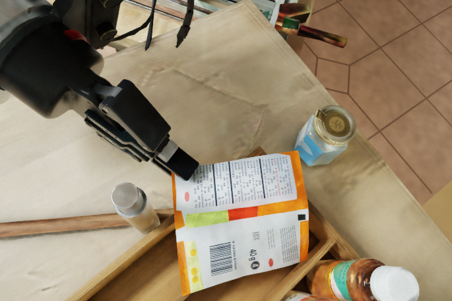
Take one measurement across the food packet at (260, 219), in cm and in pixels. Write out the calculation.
True size ≈ 13.3 cm
Edges: (175, 232), (308, 213)
Size in the image = √((308 - 175)² + (232 - 213)²) = 134 px
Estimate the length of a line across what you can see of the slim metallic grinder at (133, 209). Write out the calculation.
True size ≈ 2.4 cm
Edges: (124, 219), (146, 196)
Size in the image = √((146 - 124)² + (219 - 196)²) = 32 px
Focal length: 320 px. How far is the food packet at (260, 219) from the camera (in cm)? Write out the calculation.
Depth = focal length · true size / size in the image = 320 · 13.3 / 134 = 31.8 cm
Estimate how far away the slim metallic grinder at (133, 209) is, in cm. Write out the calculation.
Depth = focal length · true size / size in the image = 320 · 2.4 / 32 = 24.0 cm
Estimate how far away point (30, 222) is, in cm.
34.7
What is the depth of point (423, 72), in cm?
174.5
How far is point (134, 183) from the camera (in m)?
0.390
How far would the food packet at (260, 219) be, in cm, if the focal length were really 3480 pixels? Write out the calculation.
Depth = focal length · true size / size in the image = 3480 · 13.3 / 134 = 345.4 cm
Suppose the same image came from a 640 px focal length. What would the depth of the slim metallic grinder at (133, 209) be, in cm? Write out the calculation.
Depth = focal length · true size / size in the image = 640 · 2.4 / 32 = 48.0 cm
